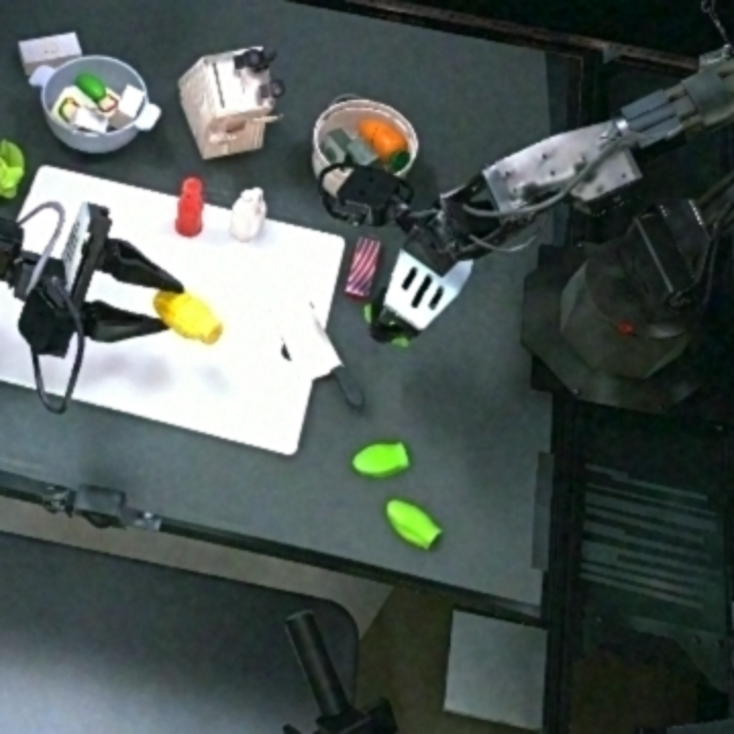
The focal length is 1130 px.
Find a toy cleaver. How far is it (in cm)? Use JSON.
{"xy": [304, 333], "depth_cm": 120.1}
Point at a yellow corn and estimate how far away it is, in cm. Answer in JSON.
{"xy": [170, 306], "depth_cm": 110.0}
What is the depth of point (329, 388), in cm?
118.0
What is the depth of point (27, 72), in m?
1.357
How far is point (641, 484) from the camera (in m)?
1.152
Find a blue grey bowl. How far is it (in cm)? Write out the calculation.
Position in the image: (49, 80)
Edge pixels: (49, 124), (138, 73)
Size in pixels = sqrt((138 - 49)**2 + (124 - 73)**2) = 103 px
Actual size ~ 12.3 cm
Depth = focal length * actual size / size in pixels = 1130 * 12.3 / 103 = 134.9 cm
